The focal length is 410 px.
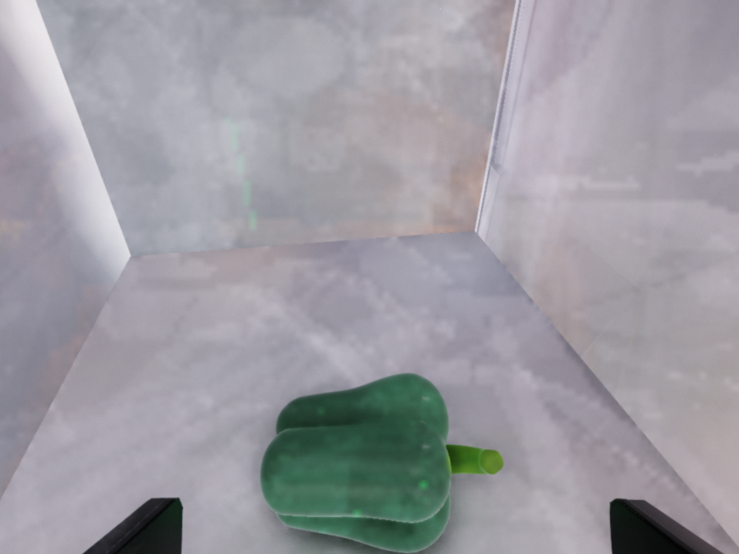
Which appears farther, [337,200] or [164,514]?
[337,200]

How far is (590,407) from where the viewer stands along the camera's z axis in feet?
0.574

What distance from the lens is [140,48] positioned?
211mm

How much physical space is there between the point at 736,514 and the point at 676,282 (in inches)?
3.02

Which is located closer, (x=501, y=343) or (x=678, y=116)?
(x=678, y=116)

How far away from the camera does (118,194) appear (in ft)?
0.811

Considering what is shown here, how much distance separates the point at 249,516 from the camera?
0.136 m

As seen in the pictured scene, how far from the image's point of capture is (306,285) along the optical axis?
246 millimetres

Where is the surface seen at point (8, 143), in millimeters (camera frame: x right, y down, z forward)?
(-141, -52, 164)

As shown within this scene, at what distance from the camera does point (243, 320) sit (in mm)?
218

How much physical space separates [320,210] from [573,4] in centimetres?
17.2

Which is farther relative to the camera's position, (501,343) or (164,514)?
(501,343)

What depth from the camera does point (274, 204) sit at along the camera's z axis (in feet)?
0.880

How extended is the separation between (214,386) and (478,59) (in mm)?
228

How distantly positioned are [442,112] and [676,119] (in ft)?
0.456

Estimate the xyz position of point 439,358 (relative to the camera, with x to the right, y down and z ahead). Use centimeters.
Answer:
(3.4, 3.9, 19.8)

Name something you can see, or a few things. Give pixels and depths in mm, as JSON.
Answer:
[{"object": "green toy pepper", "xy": [380, 461], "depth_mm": 107}]

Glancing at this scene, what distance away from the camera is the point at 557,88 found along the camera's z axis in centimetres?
20.1
